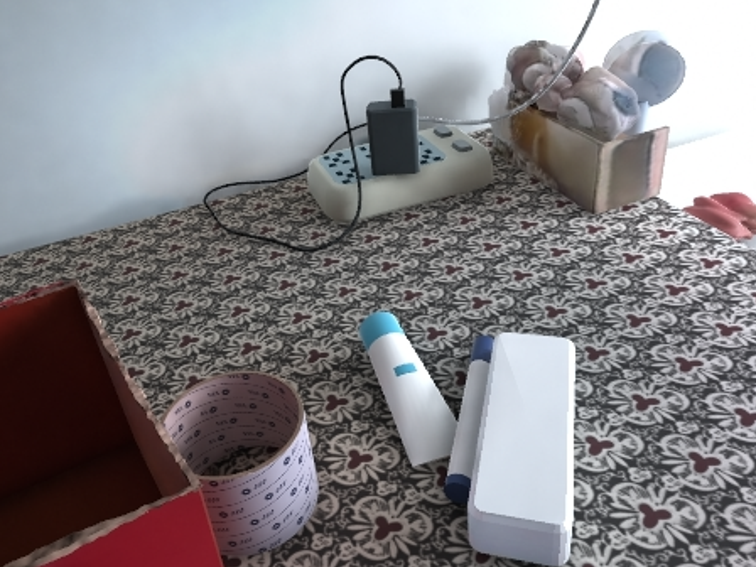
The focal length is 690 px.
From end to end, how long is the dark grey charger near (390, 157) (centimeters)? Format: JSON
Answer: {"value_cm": 7.6}
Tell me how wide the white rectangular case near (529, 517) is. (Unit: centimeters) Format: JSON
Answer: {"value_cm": 4.8}
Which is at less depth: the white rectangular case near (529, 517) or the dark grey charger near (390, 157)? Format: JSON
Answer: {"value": "white rectangular case"}
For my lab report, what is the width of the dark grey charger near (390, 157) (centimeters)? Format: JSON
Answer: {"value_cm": 4.5}
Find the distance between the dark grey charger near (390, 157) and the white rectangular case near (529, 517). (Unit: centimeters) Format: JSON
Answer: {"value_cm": 37.3}
